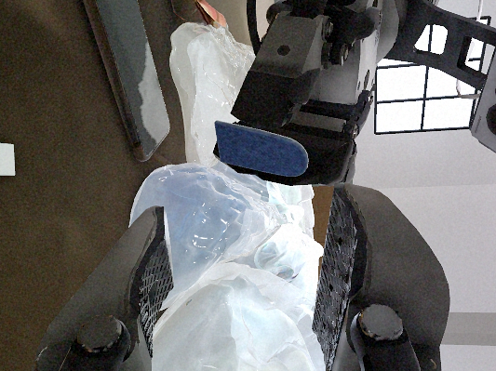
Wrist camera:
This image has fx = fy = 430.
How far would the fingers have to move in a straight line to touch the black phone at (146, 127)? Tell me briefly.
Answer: 31.8 centimeters.
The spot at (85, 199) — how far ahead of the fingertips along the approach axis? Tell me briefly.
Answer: 15.3 centimeters or so.
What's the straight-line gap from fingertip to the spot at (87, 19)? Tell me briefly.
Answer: Around 29.8 centimeters, I'd say.
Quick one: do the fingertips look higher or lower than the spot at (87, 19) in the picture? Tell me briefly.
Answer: The fingertips are lower in the picture.
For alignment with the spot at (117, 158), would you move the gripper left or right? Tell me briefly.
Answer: left
